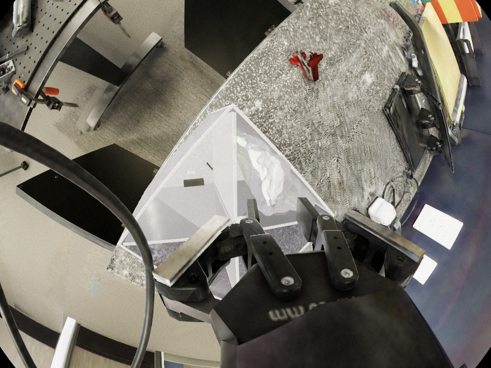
the small red clip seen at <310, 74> left-right relation to gripper: Right
remaining stroke from the jaw tips to the small red clip: 16.9cm
end-effector offset to point <400, 102>: Right: 34.7cm, up: 14.1cm, forward: 23.5cm
